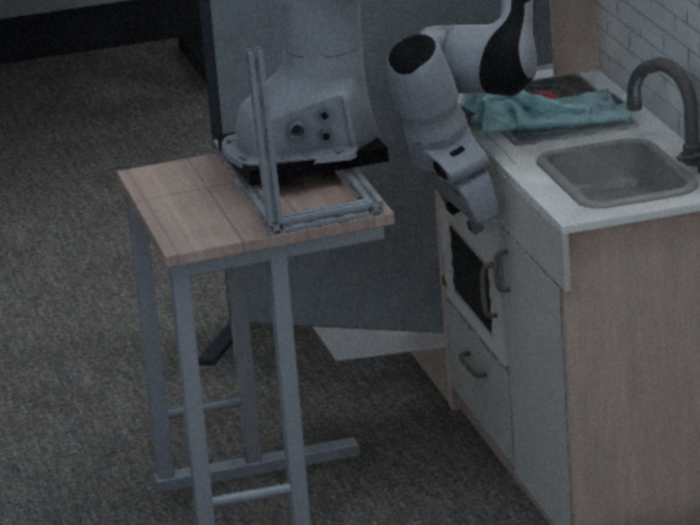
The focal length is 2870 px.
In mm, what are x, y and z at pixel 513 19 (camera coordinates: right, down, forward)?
(226, -337, 3987)

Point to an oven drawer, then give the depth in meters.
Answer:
(475, 377), 4.357 meters

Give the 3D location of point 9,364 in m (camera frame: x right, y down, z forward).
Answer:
(-0.573, 0.172, 4.826)

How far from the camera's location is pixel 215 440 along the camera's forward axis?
448.4 centimetres

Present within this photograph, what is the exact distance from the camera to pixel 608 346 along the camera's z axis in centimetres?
388.3

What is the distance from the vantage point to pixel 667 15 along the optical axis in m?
4.05

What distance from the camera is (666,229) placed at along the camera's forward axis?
12.616 feet

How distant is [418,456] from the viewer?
4.38m

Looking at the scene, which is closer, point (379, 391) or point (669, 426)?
point (669, 426)

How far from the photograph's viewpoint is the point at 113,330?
4931 mm

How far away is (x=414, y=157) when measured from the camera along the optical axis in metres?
4.02

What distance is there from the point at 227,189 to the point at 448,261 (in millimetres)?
480

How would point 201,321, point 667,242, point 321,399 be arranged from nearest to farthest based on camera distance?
point 667,242 → point 321,399 → point 201,321

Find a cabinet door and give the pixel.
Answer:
(551, 486)

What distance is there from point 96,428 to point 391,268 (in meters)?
0.57

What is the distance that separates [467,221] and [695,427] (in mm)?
437

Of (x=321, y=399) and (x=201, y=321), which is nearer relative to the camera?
(x=321, y=399)

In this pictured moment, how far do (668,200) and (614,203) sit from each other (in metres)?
0.07

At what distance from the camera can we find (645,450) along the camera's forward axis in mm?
3954

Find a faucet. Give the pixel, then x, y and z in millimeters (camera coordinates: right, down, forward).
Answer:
(685, 90), at (461, -236, 3943)
